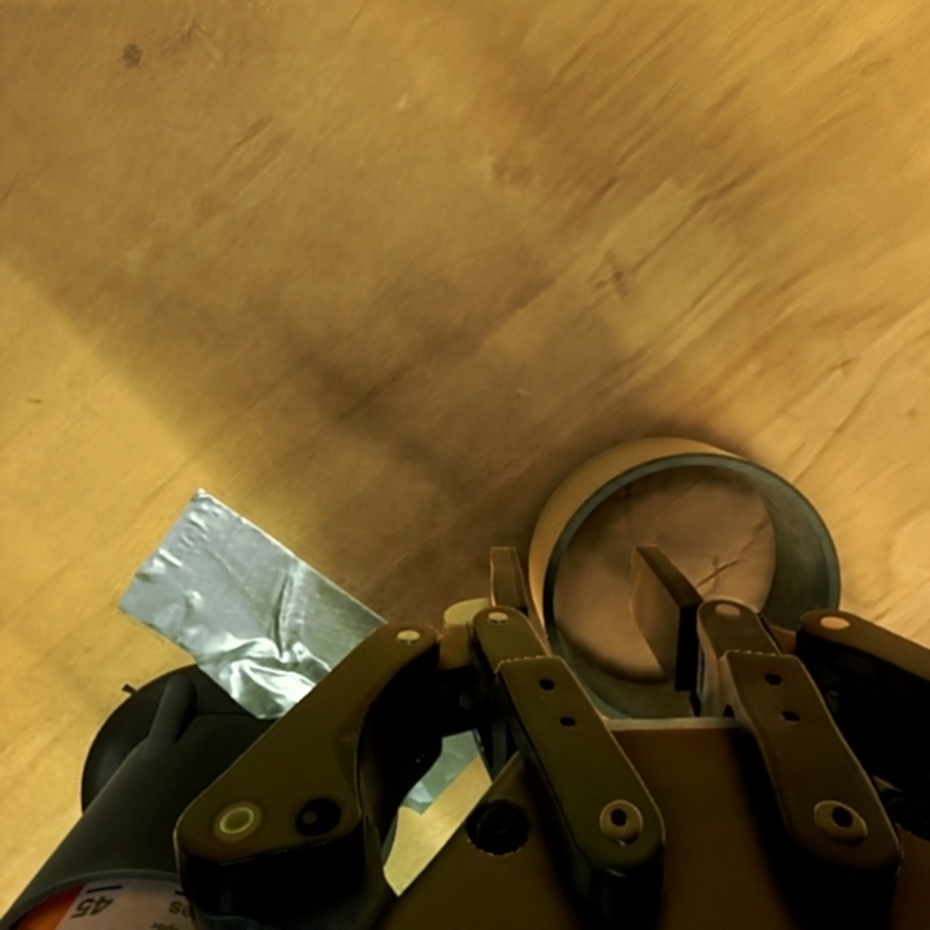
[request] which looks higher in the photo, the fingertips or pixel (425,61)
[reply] pixel (425,61)
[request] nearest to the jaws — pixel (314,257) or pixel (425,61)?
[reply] pixel (314,257)
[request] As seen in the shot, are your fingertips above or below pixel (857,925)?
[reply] above
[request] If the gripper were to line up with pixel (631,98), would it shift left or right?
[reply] right
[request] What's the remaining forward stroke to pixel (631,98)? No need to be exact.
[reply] roughly 0.03 metres
